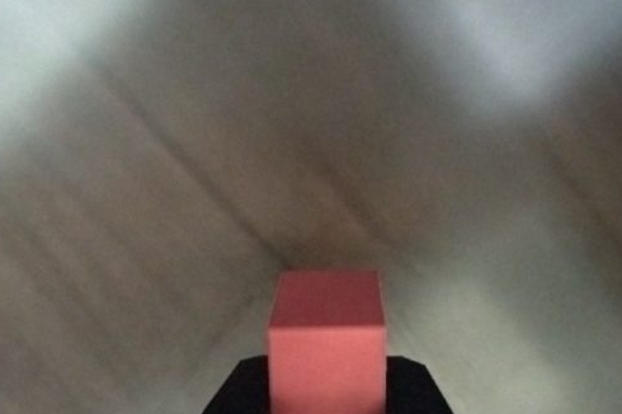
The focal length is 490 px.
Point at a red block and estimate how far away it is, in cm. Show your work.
Location: (312, 324)
Edge pixels: (267, 356), (385, 356)
Size in pixels = 385 - 267 = 118 px
Actual size ≈ 2.9 cm
Depth = focal length * actual size / size in pixels = 490 * 2.9 / 118 = 12.0 cm
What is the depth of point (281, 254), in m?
0.176
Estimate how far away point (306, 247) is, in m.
0.175
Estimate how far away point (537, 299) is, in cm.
18.1
